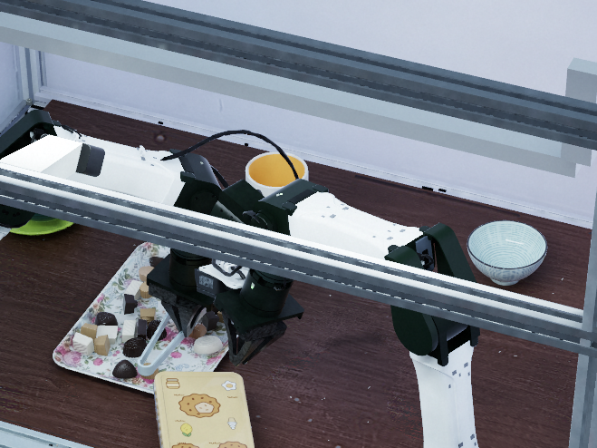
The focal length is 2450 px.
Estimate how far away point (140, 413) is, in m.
3.283
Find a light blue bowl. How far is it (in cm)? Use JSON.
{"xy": [496, 251], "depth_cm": 353.1}
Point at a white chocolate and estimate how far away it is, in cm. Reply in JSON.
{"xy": [200, 347], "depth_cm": 336.7}
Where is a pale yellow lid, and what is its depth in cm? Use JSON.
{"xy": [216, 438], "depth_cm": 315.7}
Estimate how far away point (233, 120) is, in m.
3.815
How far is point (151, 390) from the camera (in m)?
3.300
